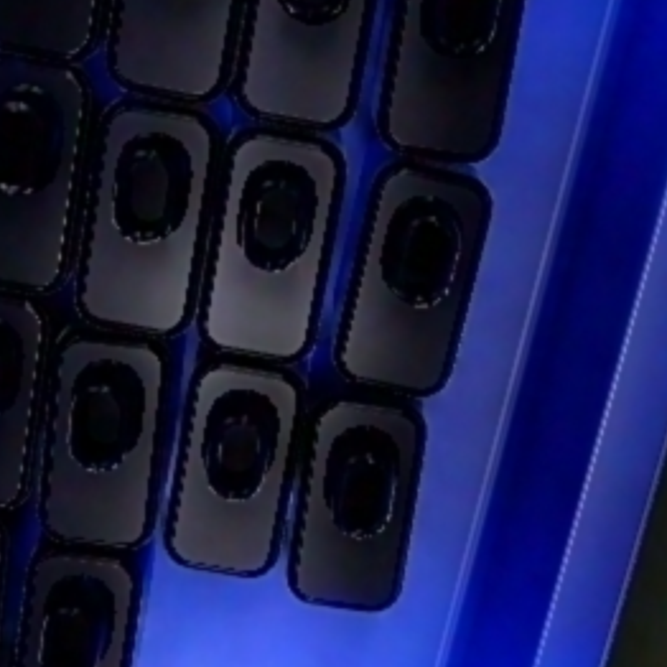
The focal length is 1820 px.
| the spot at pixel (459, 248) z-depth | 13.0 inches |
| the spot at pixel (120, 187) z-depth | 12.8 inches |
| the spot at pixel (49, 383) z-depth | 13.7 inches |
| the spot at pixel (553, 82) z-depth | 15.4 inches |
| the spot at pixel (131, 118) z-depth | 13.2 inches |
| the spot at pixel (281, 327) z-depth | 13.6 inches |
